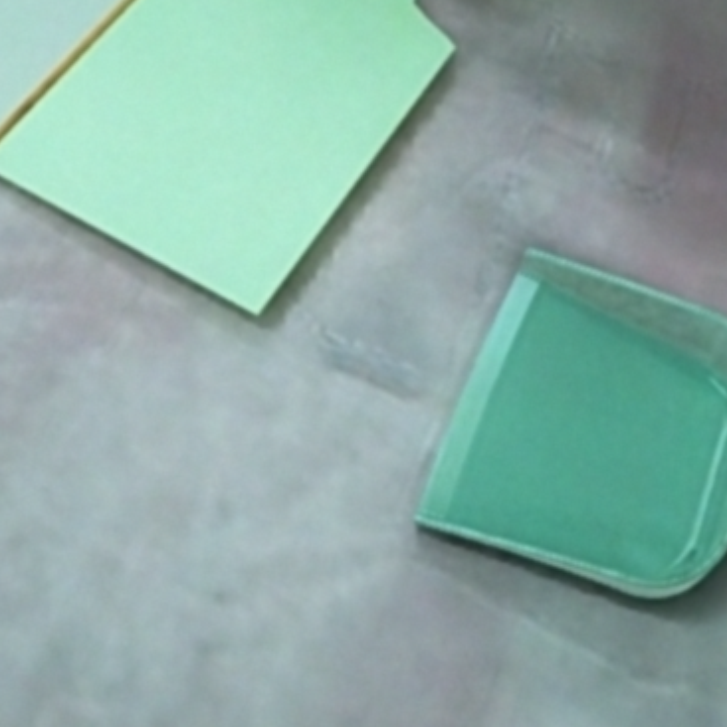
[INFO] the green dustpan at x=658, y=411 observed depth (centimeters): 71
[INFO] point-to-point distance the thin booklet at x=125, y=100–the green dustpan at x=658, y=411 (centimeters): 29
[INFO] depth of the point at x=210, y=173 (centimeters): 73
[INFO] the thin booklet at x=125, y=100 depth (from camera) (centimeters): 75
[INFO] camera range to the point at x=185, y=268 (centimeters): 70
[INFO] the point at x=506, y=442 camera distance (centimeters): 69
